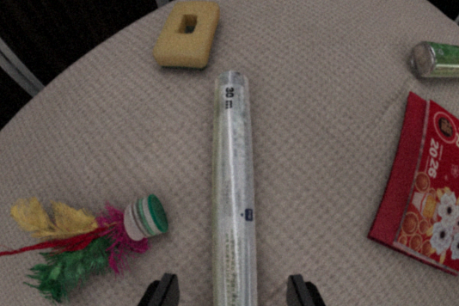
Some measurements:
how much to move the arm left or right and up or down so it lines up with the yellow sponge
Left 67 millimetres, up 195 millimetres
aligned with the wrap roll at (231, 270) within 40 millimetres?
Yes
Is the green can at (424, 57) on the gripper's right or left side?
Right
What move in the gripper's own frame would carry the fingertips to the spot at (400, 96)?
Right 234 millimetres, up 135 millimetres, forward 168 millimetres
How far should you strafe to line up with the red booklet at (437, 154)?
Right 255 millimetres
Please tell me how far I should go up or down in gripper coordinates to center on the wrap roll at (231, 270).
Down 21 millimetres
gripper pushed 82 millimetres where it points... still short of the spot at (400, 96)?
Yes
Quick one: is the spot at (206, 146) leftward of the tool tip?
Yes
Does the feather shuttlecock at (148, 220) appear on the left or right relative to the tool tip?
Left
